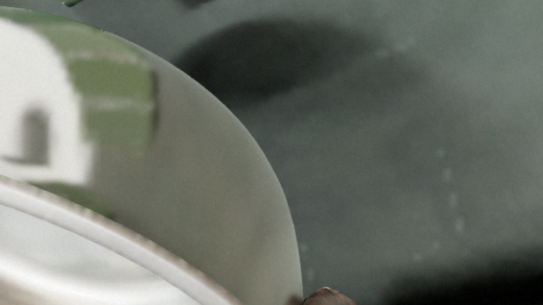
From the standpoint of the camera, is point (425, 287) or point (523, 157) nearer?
point (523, 157)

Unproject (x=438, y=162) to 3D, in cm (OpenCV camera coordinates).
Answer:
(5.5, 0.3, 21.7)

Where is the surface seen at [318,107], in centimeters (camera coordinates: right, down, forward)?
(1.5, -1.4, 21.2)

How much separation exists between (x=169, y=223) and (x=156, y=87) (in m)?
0.026

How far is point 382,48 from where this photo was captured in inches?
7.64

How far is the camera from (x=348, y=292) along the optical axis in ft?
0.879

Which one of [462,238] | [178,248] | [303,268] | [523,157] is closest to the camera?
[178,248]

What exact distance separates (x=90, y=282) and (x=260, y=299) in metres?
0.094

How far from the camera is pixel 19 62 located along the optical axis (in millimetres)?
93

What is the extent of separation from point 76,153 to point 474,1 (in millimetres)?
131

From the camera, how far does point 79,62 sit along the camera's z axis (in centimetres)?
9.8

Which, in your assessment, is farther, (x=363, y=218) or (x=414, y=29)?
(x=363, y=218)

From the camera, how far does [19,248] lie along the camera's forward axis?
169 mm

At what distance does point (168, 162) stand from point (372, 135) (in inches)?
5.19

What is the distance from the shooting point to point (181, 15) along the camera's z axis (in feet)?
0.657

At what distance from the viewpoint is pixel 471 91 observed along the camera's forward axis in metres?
0.197

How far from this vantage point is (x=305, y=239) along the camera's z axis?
0.832 ft

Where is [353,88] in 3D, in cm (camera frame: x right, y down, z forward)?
(2.5, -2.0, 20.5)

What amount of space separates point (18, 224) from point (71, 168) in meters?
0.090

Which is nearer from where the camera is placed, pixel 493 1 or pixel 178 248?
pixel 178 248

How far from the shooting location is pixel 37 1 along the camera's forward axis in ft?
0.681

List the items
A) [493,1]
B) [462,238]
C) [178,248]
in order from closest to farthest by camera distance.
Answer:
[178,248] < [493,1] < [462,238]
